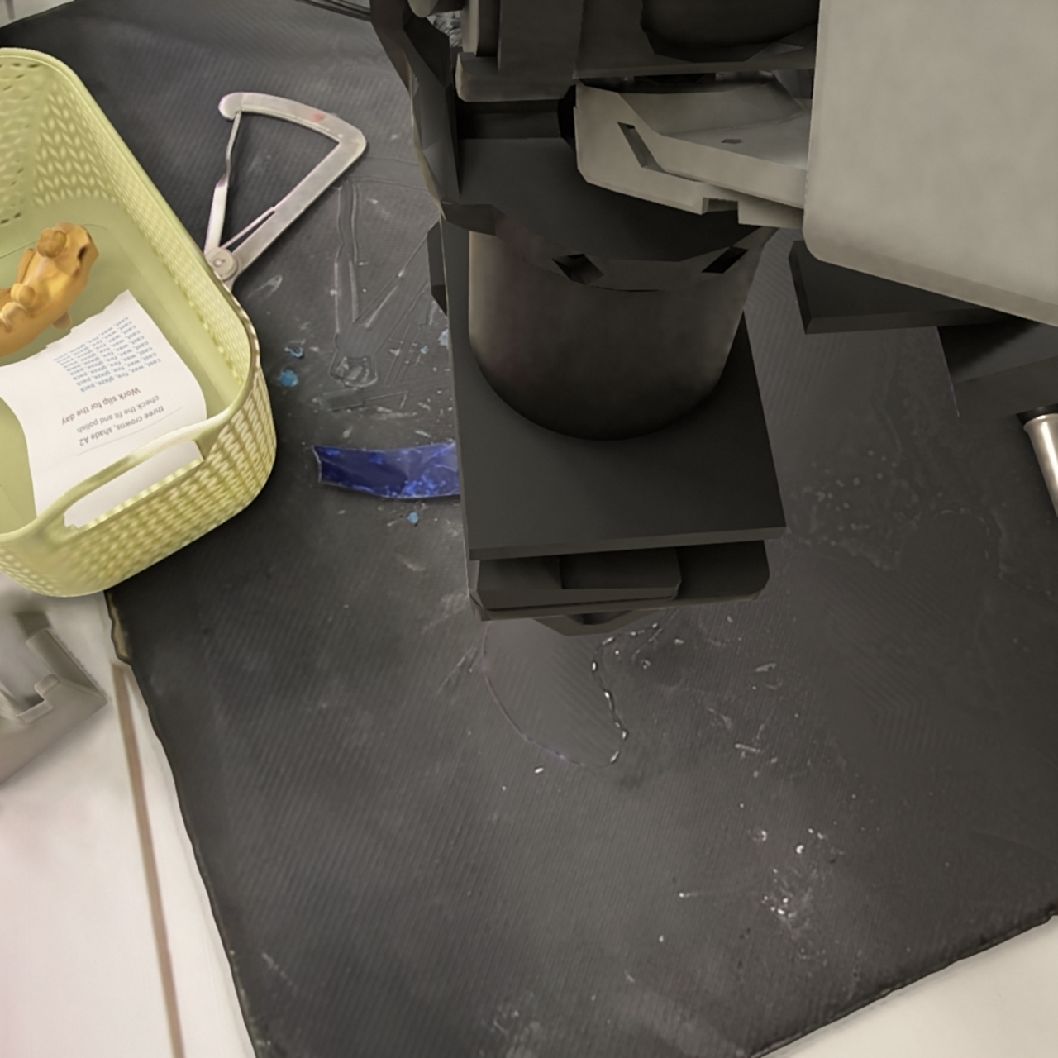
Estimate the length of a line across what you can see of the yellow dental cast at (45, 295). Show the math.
Physical size ≈ 2.4 cm
Edge pixels: (17, 273), (66, 311)
Size in pixels = √((66 - 17)² + (311 - 273)²) = 62 px
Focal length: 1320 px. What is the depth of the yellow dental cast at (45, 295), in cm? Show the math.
Depth = focal length × physical size / size in pixels = 1320 × 2.4 / 62 = 51.1 cm
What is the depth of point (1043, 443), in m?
0.488
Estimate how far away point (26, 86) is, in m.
0.477
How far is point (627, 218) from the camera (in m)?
0.220
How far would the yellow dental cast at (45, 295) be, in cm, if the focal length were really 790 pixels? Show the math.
Depth = focal length × physical size / size in pixels = 790 × 2.4 / 62 = 30.6 cm
